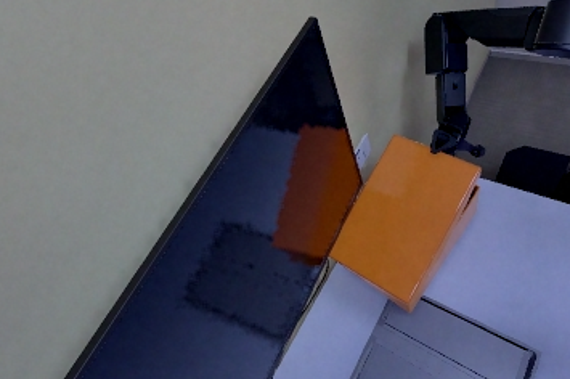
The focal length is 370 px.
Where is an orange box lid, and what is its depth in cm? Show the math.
Position in the image: (402, 204)
Edges: (371, 282), (434, 154)
Size in pixels = √((434 − 371)² + (282 − 154)²) = 143 px
Actual size ≈ 38.1 cm
Depth = focal length × actual size ÷ size in pixels = 370 × 38.1 ÷ 143 = 98.6 cm
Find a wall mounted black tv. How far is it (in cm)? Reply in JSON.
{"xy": [252, 236], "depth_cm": 59.2}
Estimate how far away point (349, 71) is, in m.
0.957
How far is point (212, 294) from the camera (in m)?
0.539
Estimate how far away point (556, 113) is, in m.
2.085
